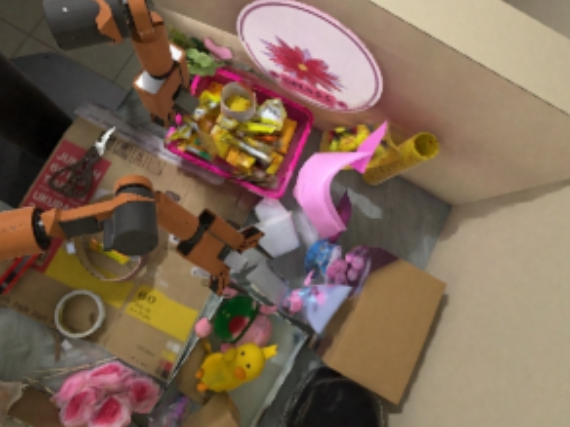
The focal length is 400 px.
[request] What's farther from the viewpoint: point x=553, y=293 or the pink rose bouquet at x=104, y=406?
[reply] the pink rose bouquet at x=104, y=406
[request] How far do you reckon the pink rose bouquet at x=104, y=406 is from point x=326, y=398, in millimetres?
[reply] ~424 mm
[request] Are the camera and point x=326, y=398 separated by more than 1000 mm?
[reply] no
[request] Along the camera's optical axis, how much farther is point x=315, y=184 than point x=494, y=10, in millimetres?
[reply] ~207 mm
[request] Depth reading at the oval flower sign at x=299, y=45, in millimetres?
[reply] ~678 mm
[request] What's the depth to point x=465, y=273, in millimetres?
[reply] ~833 mm
